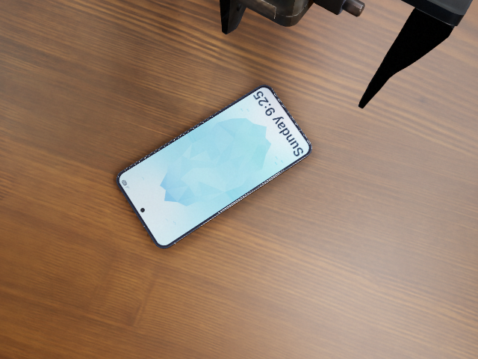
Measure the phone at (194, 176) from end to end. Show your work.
Physical size ≈ 14.7 cm
Edge pixels: (136, 215), (290, 114)
Size in pixels = sqrt((290 - 136)^2 + (215 - 114)^2) = 184 px
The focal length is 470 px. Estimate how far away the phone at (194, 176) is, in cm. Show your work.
Distance from the camera = focal length * physical size / size in pixels = 470 * 14.7 / 184 = 37.5 cm
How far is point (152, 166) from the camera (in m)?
0.371
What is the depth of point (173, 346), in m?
0.351
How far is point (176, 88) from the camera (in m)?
0.396
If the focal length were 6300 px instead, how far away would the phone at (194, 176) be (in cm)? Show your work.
Distance from the camera = focal length * physical size / size in pixels = 6300 * 14.7 / 184 = 503.3 cm
